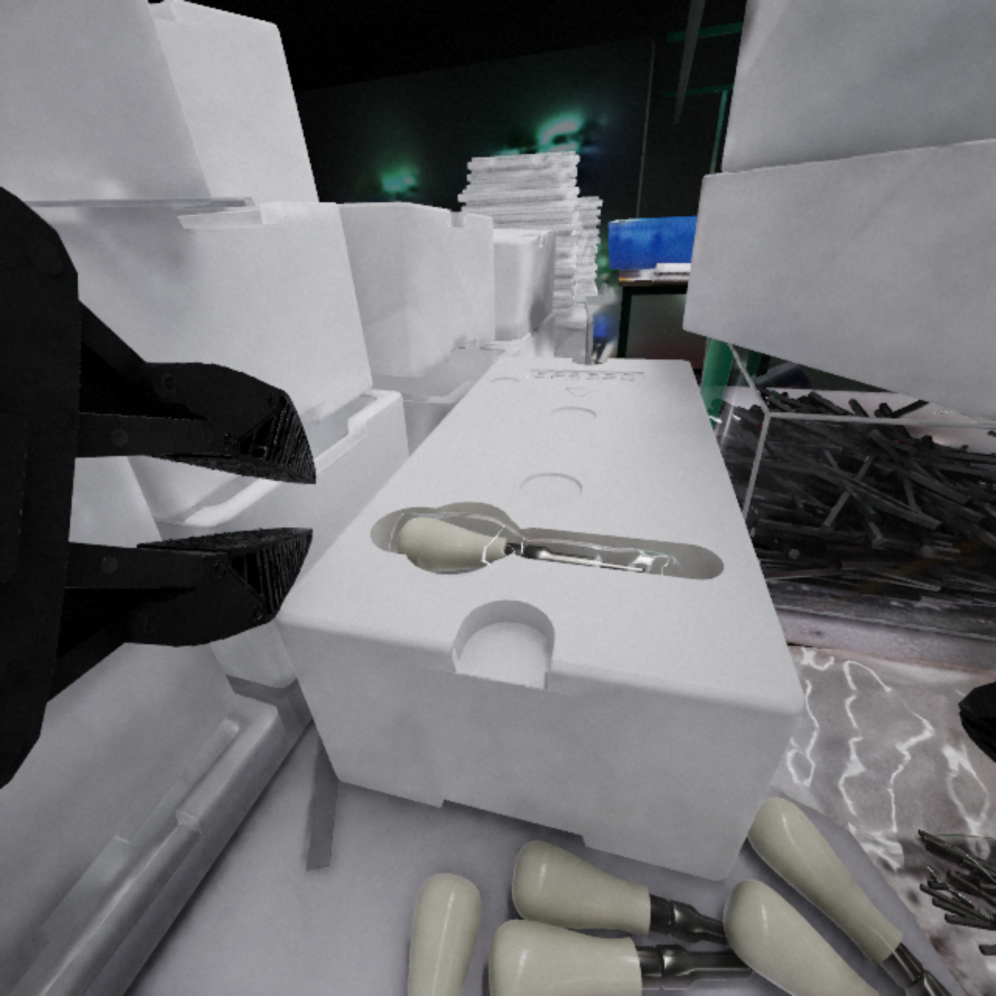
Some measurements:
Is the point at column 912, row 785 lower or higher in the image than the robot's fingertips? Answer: In the image, the point at column 912, row 785 appears lower than the robot's fingertips.
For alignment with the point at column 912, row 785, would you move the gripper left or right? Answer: It's right for the point at column 912, row 785.
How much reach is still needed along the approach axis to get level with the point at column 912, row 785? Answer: 1.0 centimetres ahead.
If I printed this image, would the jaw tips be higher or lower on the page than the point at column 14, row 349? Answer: The jaw tips are lower in the image.
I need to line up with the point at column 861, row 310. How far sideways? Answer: Best guess: 27.5 centimetres to the right.
